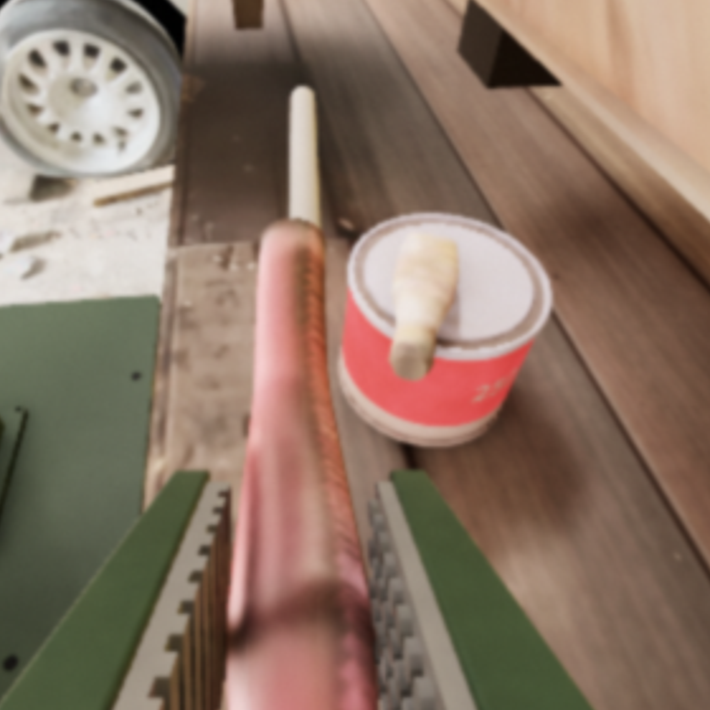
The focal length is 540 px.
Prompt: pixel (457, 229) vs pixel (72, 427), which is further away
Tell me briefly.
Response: I'd go with pixel (72, 427).

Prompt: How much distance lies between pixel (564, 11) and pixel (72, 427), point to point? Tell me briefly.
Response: Approximately 651 millimeters.

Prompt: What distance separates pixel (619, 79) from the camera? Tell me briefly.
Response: I'd estimate 121 millimeters.

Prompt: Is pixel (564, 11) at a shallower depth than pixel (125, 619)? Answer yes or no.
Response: No.

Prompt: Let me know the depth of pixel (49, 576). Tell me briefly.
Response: Estimated at 533 millimeters.

